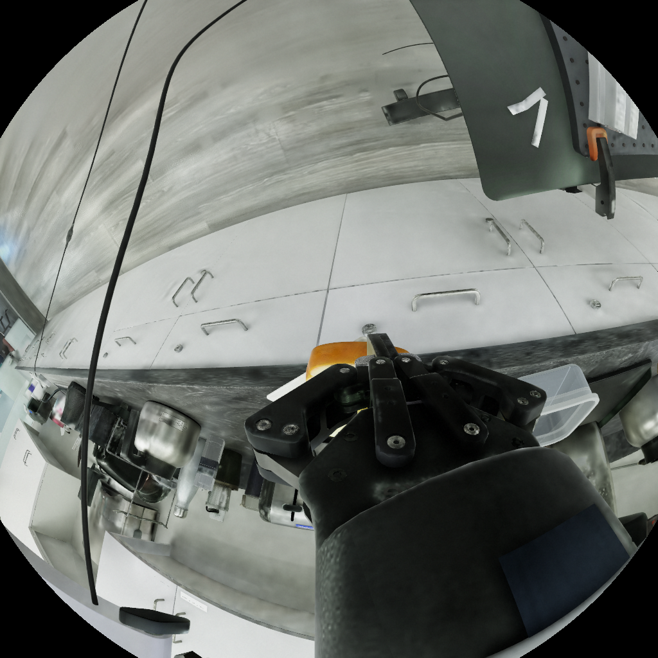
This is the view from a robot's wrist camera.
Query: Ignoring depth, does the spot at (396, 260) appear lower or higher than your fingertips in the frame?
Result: Higher
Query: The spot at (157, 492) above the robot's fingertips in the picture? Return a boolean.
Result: False
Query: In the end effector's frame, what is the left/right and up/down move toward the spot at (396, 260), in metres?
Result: Right 0.107 metres, then up 0.024 metres
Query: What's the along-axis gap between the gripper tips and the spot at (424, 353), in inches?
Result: 5.1 inches
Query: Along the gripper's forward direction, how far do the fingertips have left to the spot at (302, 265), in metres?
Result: 0.430 metres
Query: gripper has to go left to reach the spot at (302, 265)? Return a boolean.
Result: True
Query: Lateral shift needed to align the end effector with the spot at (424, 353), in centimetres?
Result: Right 9.3 centimetres
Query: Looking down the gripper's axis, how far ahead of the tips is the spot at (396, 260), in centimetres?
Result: 34.4 centimetres
